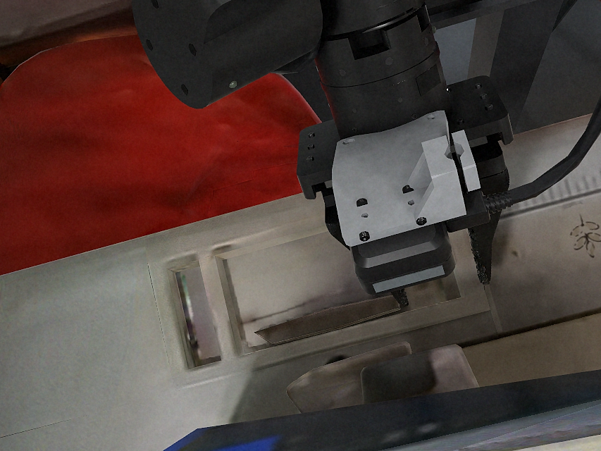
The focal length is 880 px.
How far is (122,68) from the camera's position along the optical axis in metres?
1.073

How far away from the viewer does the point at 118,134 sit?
997 mm

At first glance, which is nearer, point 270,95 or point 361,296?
point 361,296

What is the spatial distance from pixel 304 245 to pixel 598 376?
0.247 meters

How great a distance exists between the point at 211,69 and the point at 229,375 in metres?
0.229

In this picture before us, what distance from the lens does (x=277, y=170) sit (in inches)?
38.08

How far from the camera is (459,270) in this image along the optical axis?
50.9 centimetres

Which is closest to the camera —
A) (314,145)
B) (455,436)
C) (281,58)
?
(455,436)

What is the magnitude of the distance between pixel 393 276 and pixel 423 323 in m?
0.146

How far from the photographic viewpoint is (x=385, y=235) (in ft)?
1.189

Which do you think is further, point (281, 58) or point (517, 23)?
point (517, 23)

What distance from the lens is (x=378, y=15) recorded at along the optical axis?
0.383m

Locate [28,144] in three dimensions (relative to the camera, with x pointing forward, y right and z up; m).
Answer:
(1.029, -0.320, 0.096)

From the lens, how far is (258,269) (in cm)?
53.9

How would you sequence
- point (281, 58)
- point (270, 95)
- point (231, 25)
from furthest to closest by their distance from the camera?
1. point (270, 95)
2. point (281, 58)
3. point (231, 25)

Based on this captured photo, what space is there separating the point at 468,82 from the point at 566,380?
18.4cm

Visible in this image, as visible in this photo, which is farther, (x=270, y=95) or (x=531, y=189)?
(x=270, y=95)

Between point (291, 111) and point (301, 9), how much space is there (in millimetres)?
662

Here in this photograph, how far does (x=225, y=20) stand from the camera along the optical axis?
0.331 metres

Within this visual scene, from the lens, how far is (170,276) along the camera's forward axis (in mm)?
535

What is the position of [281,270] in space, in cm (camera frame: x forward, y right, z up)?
(53.7, -1.2, -2.8)

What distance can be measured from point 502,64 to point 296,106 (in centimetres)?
37.0

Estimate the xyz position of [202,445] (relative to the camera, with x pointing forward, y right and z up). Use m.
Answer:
(0.367, -0.041, -0.092)
